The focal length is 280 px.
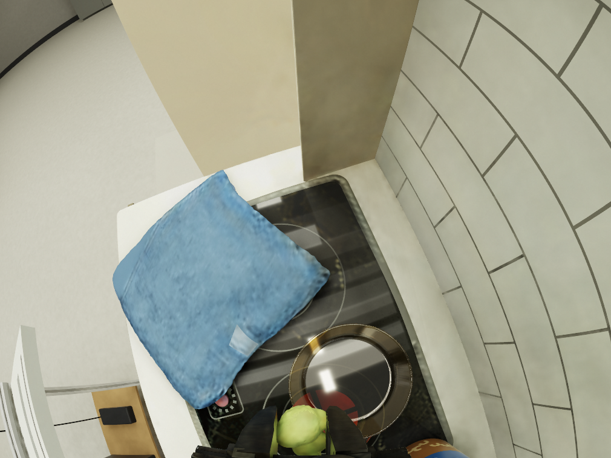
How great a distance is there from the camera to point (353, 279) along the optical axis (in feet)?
0.71

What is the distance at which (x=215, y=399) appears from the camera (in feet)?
0.57

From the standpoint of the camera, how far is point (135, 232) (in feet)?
0.80

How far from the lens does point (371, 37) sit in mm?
134

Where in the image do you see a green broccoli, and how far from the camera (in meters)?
(299, 428), 0.116 meters

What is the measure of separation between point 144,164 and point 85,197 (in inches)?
14.81

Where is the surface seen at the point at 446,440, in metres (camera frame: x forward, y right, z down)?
(0.160, 0.116, 0.175)

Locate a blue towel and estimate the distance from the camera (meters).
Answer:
(193,308), 0.200 meters

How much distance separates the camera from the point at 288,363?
0.19 metres

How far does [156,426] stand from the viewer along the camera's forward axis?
6.80 inches

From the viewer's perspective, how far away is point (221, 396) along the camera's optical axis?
175mm

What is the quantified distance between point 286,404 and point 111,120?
175.1cm

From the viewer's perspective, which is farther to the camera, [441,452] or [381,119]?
[381,119]

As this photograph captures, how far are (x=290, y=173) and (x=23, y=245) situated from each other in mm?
1734

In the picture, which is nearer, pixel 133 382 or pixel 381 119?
pixel 381 119

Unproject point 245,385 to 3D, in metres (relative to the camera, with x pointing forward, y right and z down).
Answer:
(0.187, -0.046, 0.120)

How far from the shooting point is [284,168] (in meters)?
0.27

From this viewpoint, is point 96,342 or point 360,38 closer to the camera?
point 360,38

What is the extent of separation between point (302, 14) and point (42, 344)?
60.39 inches
